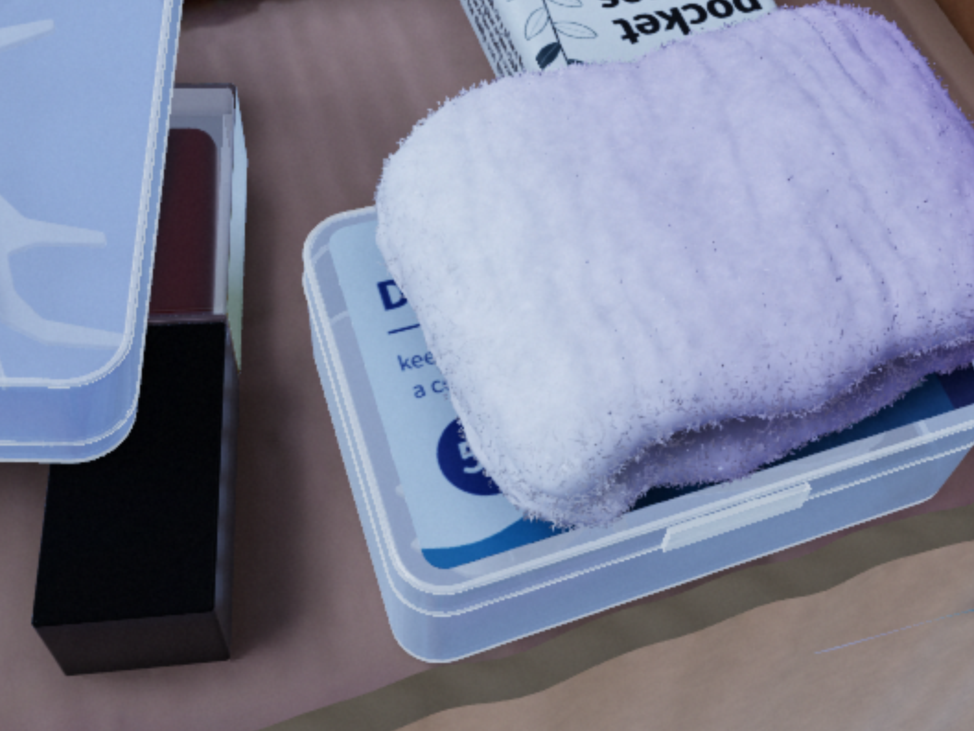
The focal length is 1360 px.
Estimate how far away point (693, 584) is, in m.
0.194
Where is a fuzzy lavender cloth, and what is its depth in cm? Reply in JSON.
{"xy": [586, 328], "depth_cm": 15.1}
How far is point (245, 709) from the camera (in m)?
0.175
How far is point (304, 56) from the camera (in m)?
0.238
